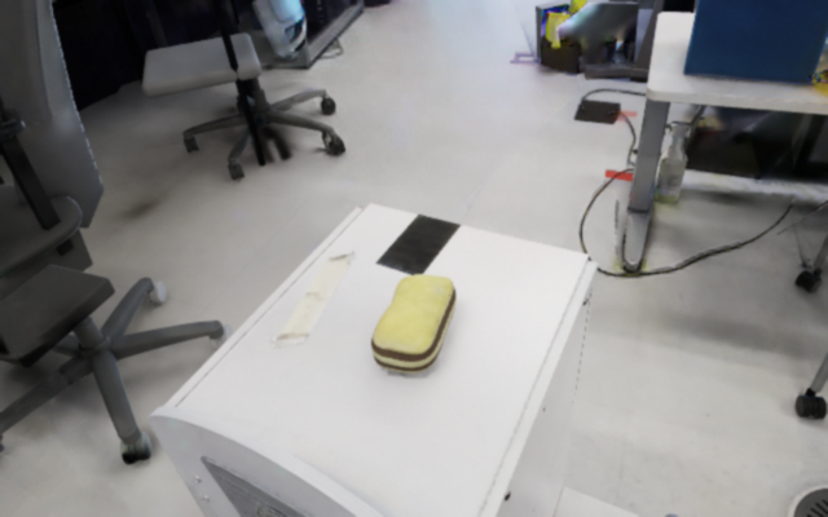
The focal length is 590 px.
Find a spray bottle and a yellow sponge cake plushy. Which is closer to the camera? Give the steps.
Spray bottle: at (666, 171), depth ≈ 194.1 cm
Yellow sponge cake plushy: at (419, 336), depth ≈ 42.3 cm
Depths: 42.3 < 194.1
Closer to the camera: yellow sponge cake plushy
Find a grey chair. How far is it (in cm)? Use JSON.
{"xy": [35, 266], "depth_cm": 117.8}
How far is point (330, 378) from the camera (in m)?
0.453
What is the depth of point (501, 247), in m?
0.562
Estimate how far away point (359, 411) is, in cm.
42.7
